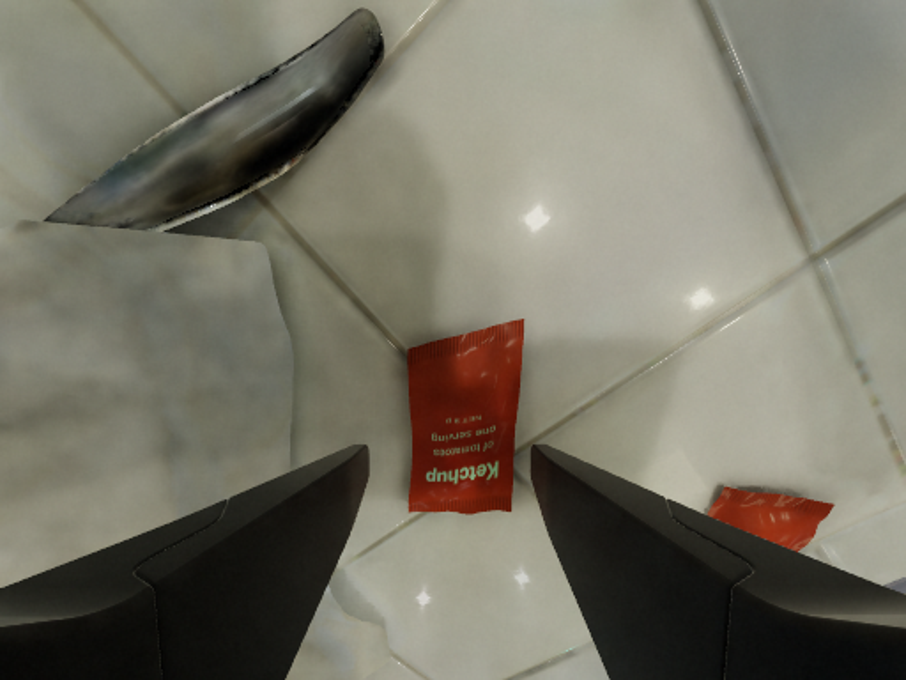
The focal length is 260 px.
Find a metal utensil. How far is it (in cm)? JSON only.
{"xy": [292, 110], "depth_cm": 6.4}
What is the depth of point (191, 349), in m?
0.078
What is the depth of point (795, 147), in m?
0.067
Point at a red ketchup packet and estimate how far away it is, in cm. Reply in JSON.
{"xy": [445, 378], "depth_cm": 8.1}
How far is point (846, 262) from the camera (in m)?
0.075
